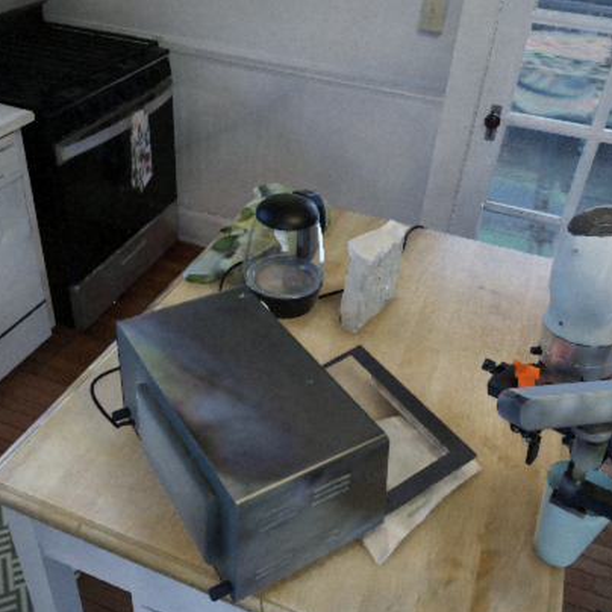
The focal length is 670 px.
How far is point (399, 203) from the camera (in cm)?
269.9
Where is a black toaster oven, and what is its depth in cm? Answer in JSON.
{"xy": [247, 465], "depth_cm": 74.1}
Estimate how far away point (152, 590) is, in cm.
94.7
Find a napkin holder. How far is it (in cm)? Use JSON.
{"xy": [376, 296], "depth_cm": 127.4}
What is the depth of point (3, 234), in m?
2.140
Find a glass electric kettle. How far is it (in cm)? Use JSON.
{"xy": [273, 267], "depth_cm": 121.9}
